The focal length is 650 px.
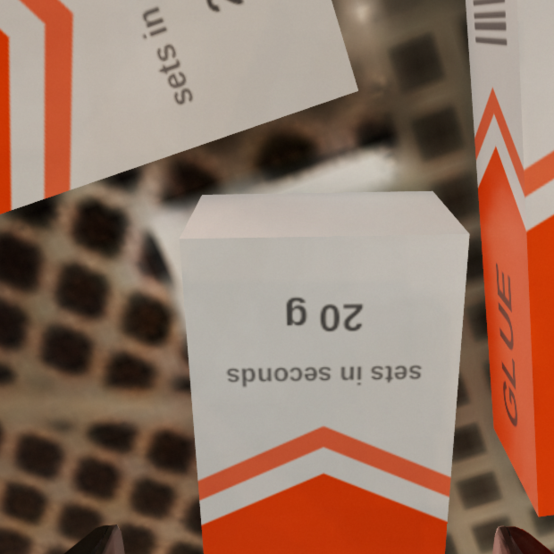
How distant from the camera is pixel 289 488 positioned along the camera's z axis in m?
0.10

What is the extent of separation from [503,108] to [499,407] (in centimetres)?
5.4

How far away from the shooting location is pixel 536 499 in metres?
0.10

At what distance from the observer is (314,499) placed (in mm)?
99

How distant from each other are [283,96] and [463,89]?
36 millimetres

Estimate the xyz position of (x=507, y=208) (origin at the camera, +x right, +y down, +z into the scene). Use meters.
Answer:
(0.032, -0.010, 0.089)

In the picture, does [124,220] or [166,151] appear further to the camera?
[124,220]

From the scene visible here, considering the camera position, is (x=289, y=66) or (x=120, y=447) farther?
(x=120, y=447)

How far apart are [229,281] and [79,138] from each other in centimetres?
2.6

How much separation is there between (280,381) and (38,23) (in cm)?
5.5

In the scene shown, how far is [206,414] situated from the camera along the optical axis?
0.09 metres

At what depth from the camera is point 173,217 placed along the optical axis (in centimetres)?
10.7

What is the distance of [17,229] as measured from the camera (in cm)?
10.9

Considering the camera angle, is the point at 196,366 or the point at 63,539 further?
the point at 63,539

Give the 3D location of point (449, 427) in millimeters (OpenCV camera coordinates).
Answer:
(25, 22, 94)

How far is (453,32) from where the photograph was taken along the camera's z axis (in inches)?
3.77

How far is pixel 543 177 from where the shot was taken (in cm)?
8.0

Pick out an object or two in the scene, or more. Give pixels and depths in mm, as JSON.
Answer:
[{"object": "loose glue box", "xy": [300, 491], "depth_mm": 98}]
